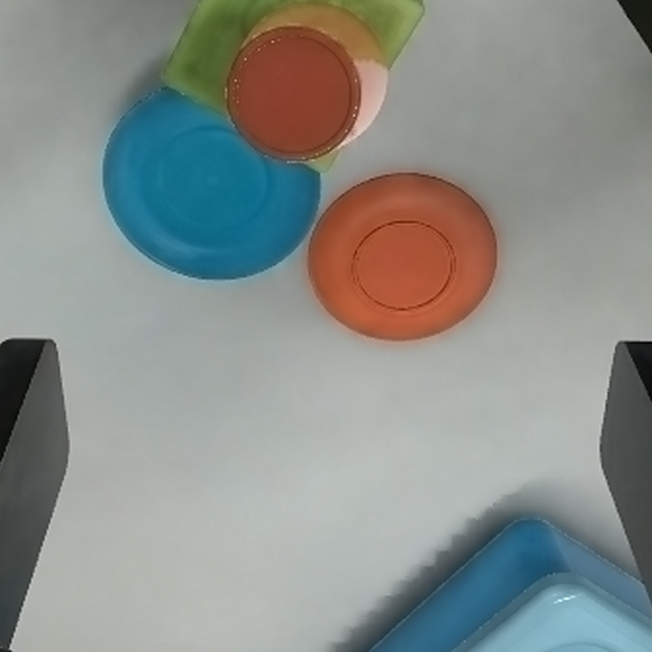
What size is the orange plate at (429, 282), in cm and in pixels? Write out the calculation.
Actual span ≈ 9.6 cm
Edges: (309, 257), (496, 257)
Span in the image = 496 - 309 = 187 px
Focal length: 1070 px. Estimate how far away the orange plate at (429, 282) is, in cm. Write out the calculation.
Distance = focal length * actual span / span in the image = 1070 * 9.6 / 187 = 54.9 cm
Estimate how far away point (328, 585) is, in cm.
65.3
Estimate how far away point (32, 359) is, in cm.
14.1
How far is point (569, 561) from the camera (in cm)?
59.2
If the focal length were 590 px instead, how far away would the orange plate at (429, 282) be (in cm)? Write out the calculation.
Distance = focal length * actual span / span in the image = 590 * 9.6 / 187 = 30.3 cm
